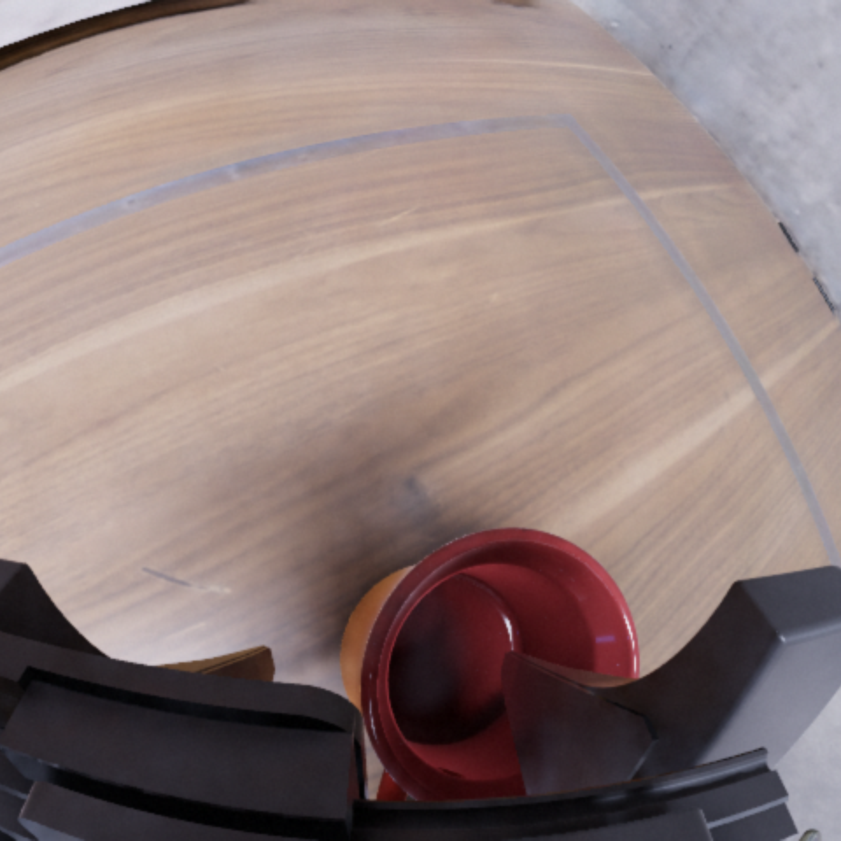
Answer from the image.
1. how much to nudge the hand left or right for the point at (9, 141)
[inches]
left 10.0in
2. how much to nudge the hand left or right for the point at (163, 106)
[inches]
left 6.0in
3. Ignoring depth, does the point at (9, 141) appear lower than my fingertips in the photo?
no
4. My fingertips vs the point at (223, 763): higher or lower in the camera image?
higher
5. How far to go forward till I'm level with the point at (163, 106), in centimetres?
23.2cm
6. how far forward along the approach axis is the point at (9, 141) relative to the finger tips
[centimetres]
19.0cm
